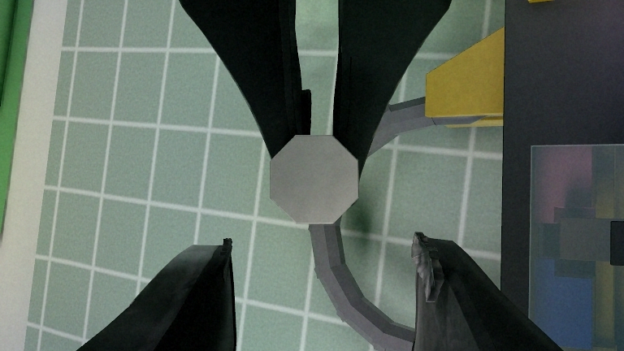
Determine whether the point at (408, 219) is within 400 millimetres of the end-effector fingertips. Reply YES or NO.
YES
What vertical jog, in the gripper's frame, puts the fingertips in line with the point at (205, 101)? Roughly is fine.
It's 9 centimetres down in the gripper's frame.
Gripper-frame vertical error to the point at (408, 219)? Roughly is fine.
Shift 12 centimetres down.
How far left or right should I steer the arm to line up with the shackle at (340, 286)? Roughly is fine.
1 centimetre right, approximately.
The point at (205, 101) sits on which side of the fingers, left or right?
Left for the point at (205, 101).
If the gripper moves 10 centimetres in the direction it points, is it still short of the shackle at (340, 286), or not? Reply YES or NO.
YES
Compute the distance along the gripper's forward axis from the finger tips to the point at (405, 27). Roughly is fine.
It's 4 centimetres.
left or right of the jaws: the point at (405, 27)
Right, I think.
